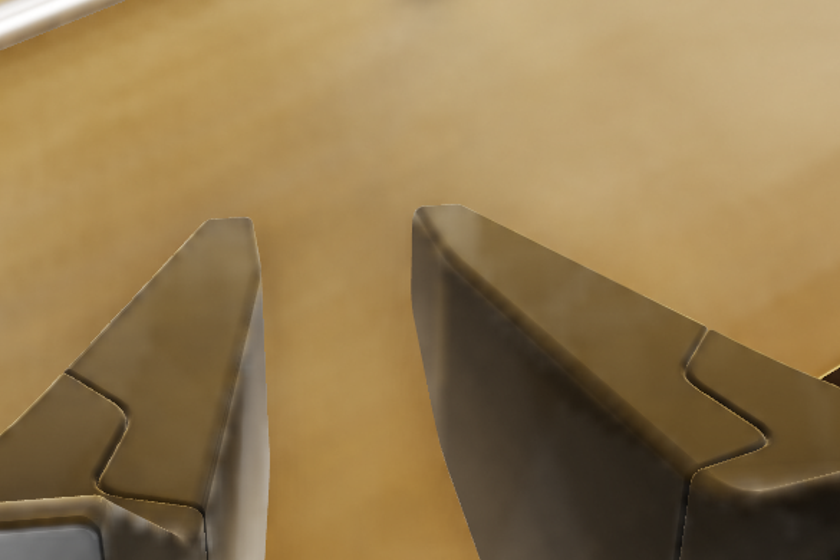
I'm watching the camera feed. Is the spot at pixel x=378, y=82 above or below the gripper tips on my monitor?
In the photo, the spot at pixel x=378, y=82 is above the gripper tips.

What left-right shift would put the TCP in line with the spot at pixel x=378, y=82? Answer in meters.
Probably 0.014 m to the right.

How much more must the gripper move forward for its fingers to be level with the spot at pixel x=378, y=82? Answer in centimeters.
6.4 cm.

